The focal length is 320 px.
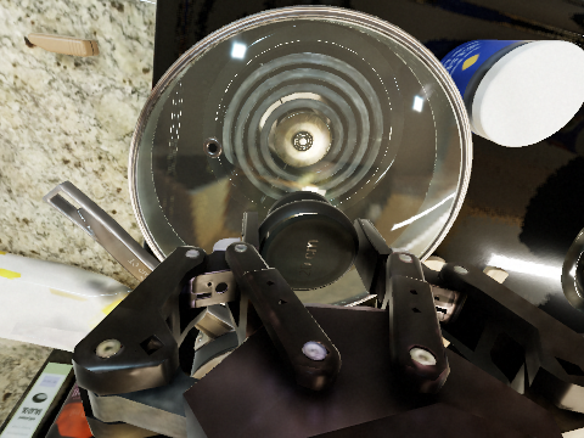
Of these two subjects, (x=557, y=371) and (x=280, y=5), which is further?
(x=280, y=5)

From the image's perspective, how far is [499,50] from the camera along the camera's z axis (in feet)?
0.76

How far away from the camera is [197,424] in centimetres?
6.3

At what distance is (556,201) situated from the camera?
368 mm

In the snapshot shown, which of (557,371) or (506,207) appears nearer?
(557,371)

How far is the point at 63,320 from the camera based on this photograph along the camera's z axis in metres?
0.40

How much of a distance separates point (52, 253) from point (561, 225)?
63.6 centimetres

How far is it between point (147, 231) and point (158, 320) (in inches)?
5.25

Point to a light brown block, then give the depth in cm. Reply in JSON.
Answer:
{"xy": [80, 43], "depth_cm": 27.4}

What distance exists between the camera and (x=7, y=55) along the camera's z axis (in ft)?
0.96

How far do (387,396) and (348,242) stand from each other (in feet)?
0.27

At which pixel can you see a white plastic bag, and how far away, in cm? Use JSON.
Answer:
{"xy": [41, 299], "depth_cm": 38.4}

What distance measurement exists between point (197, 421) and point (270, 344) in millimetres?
26

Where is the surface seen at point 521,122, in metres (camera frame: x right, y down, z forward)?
(0.152, -0.065, 0.235)

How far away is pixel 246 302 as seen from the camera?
0.331 feet

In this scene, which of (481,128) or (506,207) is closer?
(481,128)

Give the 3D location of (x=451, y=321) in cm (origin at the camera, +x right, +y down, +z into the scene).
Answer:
(6.1, 4.0, 13.2)

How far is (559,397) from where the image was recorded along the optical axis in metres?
0.09

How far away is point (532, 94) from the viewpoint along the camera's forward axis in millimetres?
226
